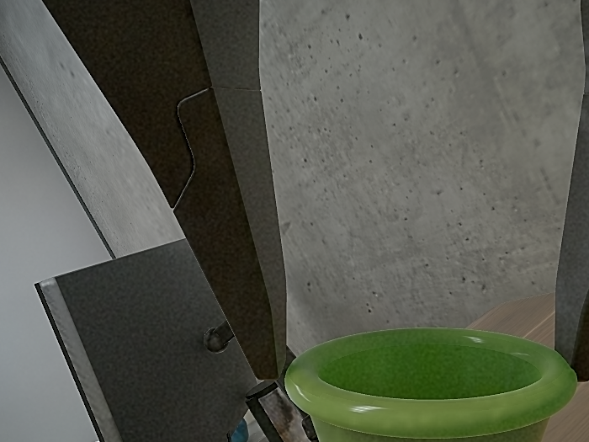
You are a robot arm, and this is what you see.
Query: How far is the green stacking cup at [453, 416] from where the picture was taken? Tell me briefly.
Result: Maybe 3.8 inches.
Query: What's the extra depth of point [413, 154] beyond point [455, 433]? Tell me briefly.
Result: 37.2 inches.
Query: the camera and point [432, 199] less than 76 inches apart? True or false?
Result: true
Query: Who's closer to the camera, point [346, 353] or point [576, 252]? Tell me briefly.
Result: It looks like point [576, 252] is nearer.
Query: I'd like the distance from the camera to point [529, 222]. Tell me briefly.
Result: I'd say 35.7 inches.
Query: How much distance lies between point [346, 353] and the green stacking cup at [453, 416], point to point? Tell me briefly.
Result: I'd say 1.6 inches.
